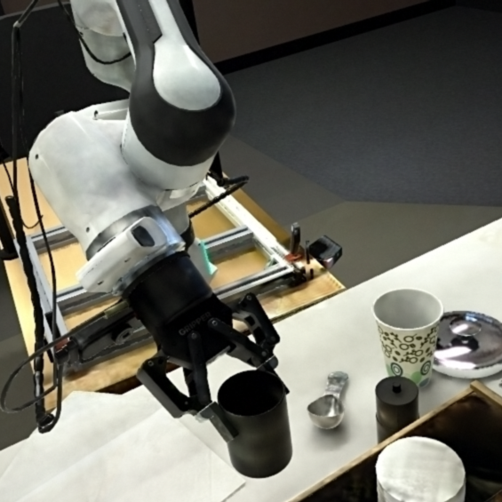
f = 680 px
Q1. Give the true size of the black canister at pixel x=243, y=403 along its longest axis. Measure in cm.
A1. 10.2 cm

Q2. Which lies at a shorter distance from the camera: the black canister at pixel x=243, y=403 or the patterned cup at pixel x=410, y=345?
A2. The black canister

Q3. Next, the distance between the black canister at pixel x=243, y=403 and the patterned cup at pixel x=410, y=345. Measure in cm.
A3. 26.1 cm

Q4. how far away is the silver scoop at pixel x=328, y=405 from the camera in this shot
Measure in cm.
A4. 88.1 cm

